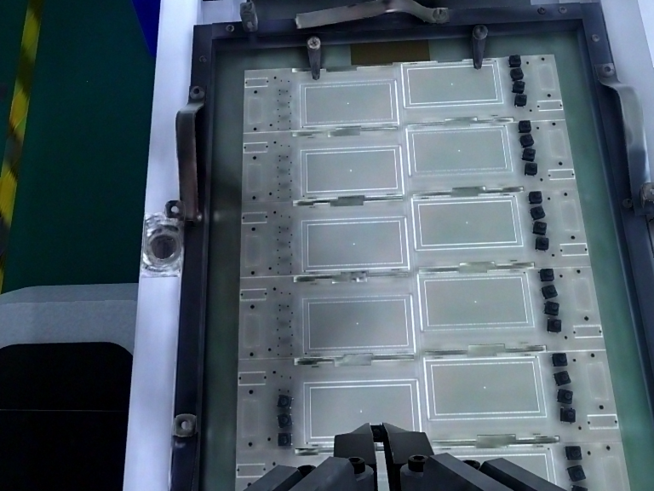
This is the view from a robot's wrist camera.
Input: From where this photo was taken, how far away is the pale rectangular panel seen at (524, 396)?
Output: 11.3 inches
Input: Which of point (575, 323) and point (81, 112) is the camera farther from?
Output: point (81, 112)
Input: Would you say point (208, 137) or point (108, 253) is farther from the camera?
Output: point (108, 253)
Input: What's the z-distance of point (169, 18) from the camera?
Output: 14.4 inches
Input: Tell me how far into the scene point (23, 395) sits, measured from the camera.
Output: 29.4 inches
